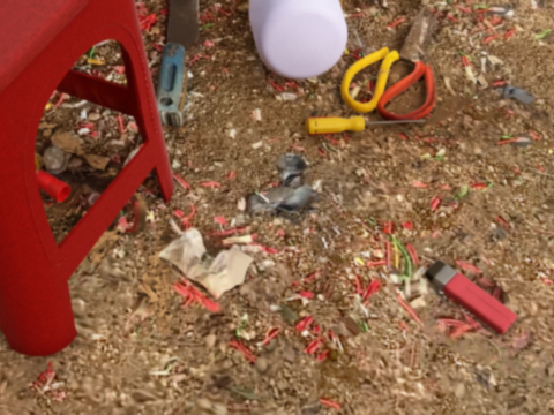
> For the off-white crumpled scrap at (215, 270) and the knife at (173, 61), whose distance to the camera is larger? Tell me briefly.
The knife is further away.
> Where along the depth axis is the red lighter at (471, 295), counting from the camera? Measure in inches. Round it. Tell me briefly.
Estimated at 29 inches.
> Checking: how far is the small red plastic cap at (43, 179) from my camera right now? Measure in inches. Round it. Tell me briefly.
I'd estimate 31 inches.
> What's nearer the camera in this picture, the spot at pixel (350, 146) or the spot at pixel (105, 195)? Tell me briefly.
I'd say the spot at pixel (105, 195).
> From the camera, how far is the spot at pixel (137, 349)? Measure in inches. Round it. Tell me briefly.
It's 27 inches away.
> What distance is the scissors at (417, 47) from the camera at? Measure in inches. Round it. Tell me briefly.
Close to 38 inches.
